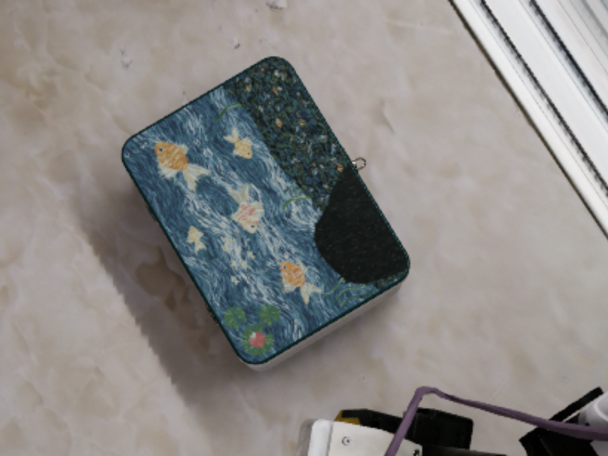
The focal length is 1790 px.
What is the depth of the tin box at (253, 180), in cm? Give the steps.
Actual size ≈ 17.9 cm
Endpoints: (202, 94), (340, 326)
Size in the image = √((340 - 202)² + (326 - 94)²) = 270 px
Depth = focal length · actual size / size in the image = 1790 · 17.9 / 270 = 118.7 cm
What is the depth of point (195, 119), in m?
1.181
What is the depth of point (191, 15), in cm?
126.9
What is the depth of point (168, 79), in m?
1.263
